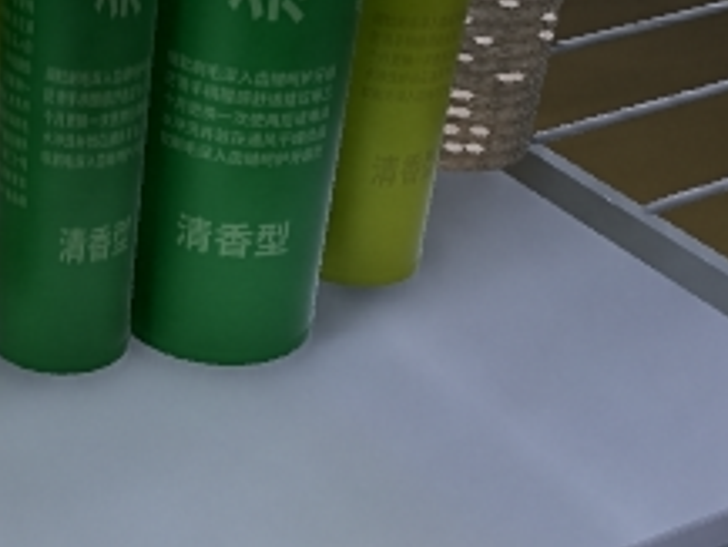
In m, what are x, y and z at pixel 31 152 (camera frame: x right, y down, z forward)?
(-0.091, -0.033, 0.432)

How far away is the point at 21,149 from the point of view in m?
0.433

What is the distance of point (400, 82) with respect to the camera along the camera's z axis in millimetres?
506

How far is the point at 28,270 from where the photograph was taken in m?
0.449

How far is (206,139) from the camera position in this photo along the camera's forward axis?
0.448 m

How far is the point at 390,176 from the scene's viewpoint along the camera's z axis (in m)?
0.522

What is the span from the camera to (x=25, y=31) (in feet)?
1.369

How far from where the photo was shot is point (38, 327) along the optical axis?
1.499ft

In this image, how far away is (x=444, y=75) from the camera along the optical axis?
20.30 inches

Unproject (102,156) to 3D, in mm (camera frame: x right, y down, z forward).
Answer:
(-72, -32, 435)

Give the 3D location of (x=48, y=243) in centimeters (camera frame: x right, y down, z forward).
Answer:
(-8.9, -0.9, 44.4)

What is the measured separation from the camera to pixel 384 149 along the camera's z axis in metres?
0.517
